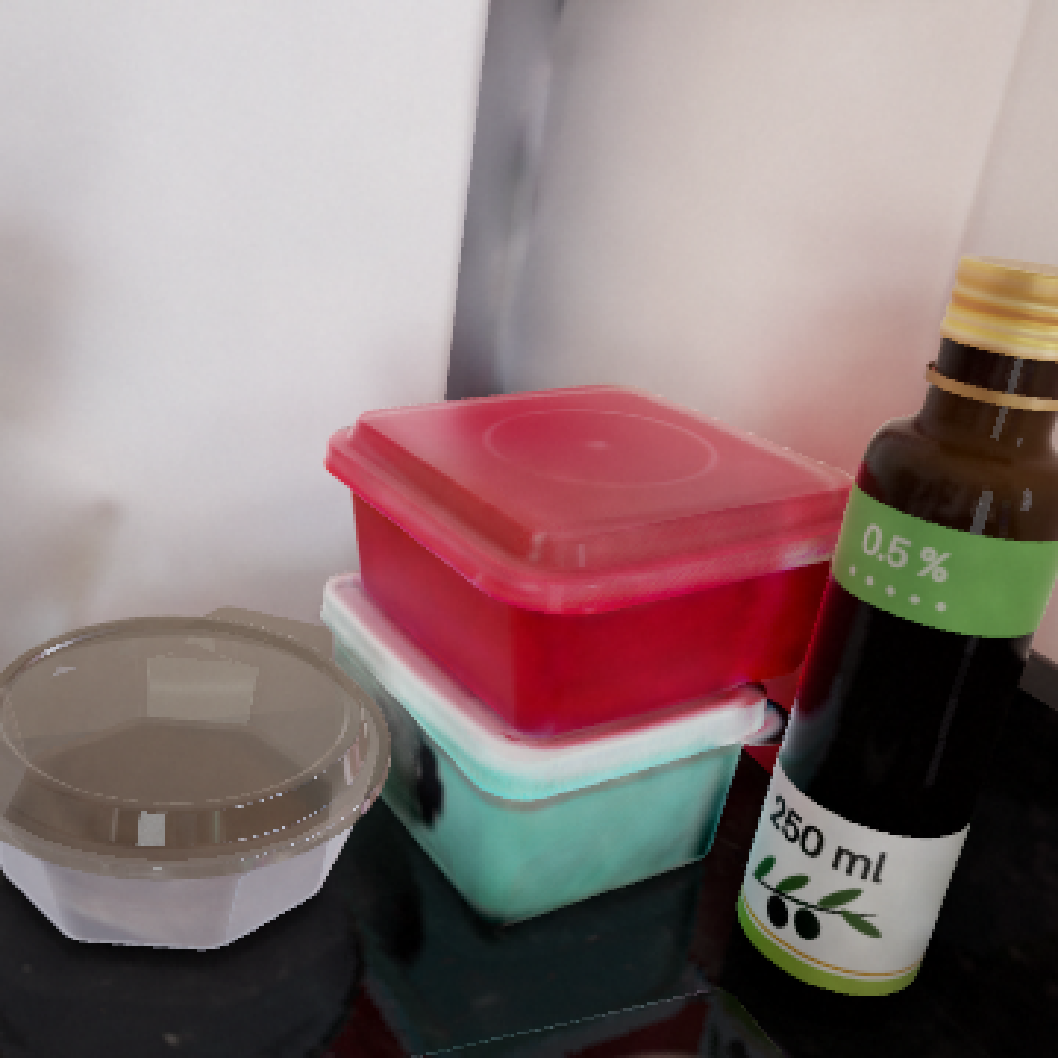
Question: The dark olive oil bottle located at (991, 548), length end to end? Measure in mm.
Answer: Estimated 187 millimetres.

